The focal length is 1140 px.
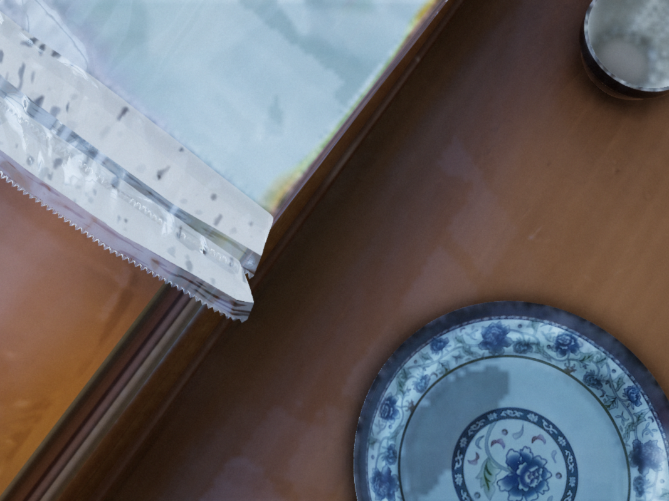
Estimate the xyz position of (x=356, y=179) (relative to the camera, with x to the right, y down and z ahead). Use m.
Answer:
(0.011, -0.034, 0.546)

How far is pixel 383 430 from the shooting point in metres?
0.500

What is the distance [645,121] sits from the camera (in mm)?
578

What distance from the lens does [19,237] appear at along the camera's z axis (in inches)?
16.35

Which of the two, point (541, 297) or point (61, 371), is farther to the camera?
point (541, 297)

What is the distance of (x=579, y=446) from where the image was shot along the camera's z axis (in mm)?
514

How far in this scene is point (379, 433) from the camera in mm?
499

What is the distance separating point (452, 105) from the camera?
566mm

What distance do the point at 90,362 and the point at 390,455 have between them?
155 mm

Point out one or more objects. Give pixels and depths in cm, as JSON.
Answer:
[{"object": "dark cup", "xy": [615, 39], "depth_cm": 58.5}]

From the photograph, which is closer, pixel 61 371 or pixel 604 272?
pixel 61 371

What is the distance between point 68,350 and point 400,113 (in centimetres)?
22.6

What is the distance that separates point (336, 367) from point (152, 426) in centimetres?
8.6

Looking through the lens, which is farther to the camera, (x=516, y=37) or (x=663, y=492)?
(x=516, y=37)

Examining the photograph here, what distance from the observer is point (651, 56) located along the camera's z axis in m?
0.584

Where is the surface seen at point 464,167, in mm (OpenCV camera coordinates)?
(63, -41, 556)

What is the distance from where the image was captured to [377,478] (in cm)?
49.2

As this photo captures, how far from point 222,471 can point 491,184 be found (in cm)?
18.9
